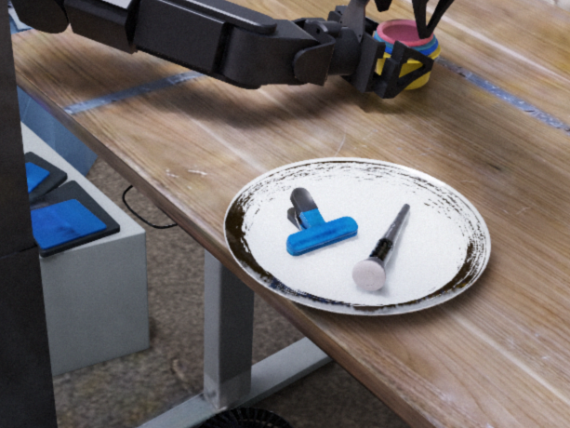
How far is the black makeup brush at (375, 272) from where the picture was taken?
About 998mm
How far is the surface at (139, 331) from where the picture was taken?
About 2177mm
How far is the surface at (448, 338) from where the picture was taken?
About 971mm
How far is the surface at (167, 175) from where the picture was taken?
About 1168mm
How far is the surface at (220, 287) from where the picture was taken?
About 1873mm
